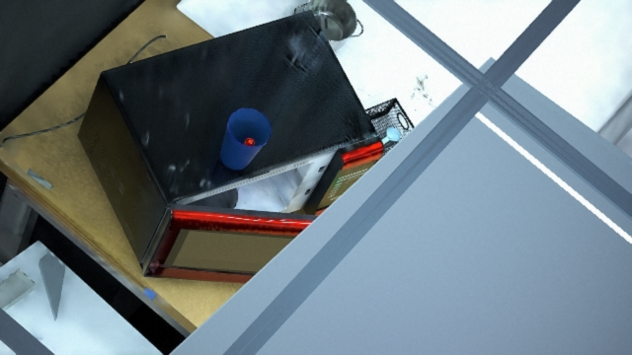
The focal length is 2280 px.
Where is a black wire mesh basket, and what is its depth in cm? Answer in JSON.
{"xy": [376, 116], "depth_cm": 493.3}
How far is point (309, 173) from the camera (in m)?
4.577
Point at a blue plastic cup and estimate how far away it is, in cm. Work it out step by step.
Location: (238, 127)
Endpoints: (227, 125), (258, 151)
Span in pixels = sqrt((258 - 227)^2 + (151 - 125)^2) = 40 px
True span ≈ 8.0 cm
Distance = focal length * true span / span in pixels = 2280 * 8.0 / 40 = 456.0 cm
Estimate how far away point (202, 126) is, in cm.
446.7
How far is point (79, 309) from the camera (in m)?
4.812
